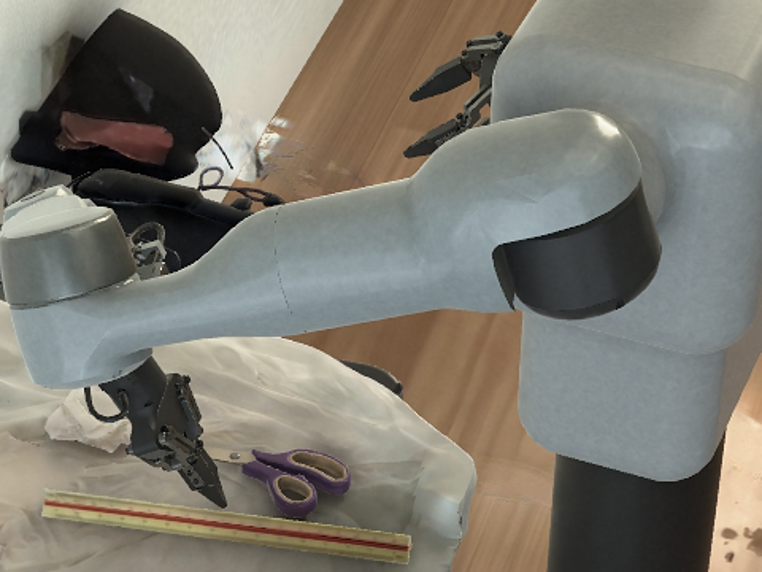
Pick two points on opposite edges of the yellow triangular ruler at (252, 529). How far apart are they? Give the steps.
True size ≈ 32.3 cm
Edge pixels: (44, 502), (409, 550)
Apparent size = √((409 − 44)² + (550 − 502)²) = 368 px
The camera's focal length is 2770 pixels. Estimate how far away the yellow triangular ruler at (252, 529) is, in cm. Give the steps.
Depth = focal length × true size ÷ apparent size = 2770 × 32.3 ÷ 368 = 243.1 cm
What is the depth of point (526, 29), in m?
1.87
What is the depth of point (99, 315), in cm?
185.9
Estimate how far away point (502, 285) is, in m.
1.78
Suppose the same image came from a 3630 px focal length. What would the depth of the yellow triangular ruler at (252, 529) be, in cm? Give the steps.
Depth = focal length × true size ÷ apparent size = 3630 × 32.3 ÷ 368 = 318.6 cm
